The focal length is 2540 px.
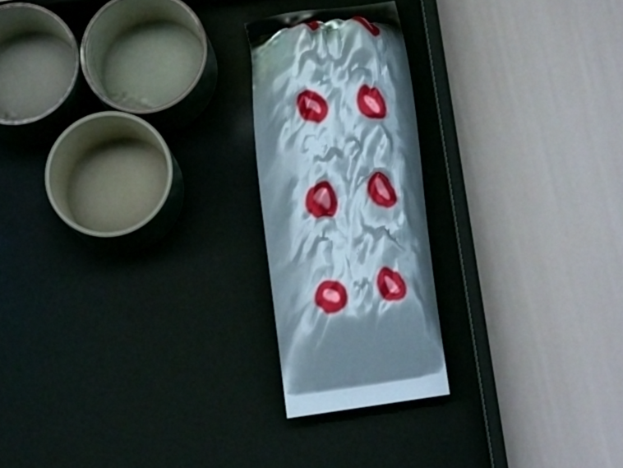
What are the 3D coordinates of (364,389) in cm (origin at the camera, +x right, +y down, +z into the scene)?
(2.3, 6.8, 110.5)

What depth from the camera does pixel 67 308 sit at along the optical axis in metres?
1.140

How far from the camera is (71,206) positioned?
1.140 m

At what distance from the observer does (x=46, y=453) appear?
3.695ft

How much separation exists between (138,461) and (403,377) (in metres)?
0.124

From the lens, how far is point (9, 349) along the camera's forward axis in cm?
113.8

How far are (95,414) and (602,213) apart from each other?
0.793ft

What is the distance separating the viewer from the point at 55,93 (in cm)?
115.5

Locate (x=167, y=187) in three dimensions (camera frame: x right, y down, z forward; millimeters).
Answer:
(-63, -20, 1102)

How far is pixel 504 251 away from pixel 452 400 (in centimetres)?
7.2

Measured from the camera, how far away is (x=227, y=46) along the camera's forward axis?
1.158m

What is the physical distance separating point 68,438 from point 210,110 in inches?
6.35

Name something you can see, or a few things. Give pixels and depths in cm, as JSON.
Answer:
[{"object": "cup", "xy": [29, 53], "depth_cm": 116.0}]

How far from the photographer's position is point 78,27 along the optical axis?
3.831 ft

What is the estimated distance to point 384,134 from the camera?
1.115 meters
